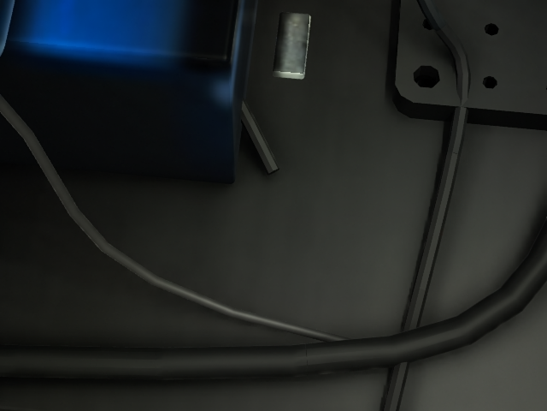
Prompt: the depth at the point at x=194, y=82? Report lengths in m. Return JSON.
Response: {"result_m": 0.466}

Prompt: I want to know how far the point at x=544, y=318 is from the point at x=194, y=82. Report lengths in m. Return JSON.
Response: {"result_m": 0.162}

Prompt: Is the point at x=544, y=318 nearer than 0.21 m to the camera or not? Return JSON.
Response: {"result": false}

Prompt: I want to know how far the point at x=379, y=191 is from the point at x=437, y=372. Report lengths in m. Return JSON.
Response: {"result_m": 0.077}

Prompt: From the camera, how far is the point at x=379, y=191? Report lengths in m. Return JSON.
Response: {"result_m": 0.534}

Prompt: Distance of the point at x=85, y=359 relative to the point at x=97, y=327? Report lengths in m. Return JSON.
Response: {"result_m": 0.021}

